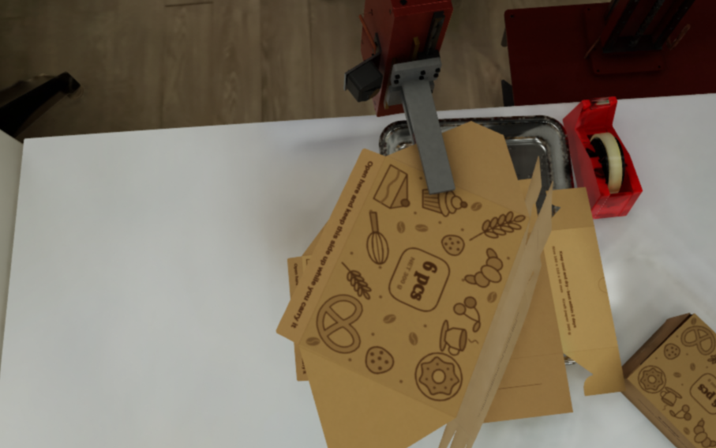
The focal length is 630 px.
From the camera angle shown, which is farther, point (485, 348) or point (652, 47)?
point (652, 47)

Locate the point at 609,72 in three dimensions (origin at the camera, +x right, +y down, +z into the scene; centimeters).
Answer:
(61.6, -37.1, 153.7)

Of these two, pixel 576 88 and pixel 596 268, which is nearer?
pixel 596 268

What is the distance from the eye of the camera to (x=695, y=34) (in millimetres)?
1561

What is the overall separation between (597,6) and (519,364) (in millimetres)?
1139

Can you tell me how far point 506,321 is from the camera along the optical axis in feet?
1.986

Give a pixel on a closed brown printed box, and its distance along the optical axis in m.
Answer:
[689, 386], 0.787 m

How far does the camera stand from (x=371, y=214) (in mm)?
482

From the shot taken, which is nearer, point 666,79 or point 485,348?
point 485,348

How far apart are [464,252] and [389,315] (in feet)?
0.248

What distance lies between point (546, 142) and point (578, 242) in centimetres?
18.7

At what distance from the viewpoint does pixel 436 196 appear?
0.490m

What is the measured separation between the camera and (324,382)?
1.457 ft

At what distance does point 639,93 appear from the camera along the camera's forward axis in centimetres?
153.2

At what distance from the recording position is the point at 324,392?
1.451 feet

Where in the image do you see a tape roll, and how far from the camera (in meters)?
[614,174], 0.836 meters

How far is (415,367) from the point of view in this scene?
45.2 cm

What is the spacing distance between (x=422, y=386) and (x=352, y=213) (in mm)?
137

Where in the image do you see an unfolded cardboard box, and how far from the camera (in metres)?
(438, 336), 0.460 metres

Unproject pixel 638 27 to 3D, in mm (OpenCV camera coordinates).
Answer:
(660, -463, 1478)
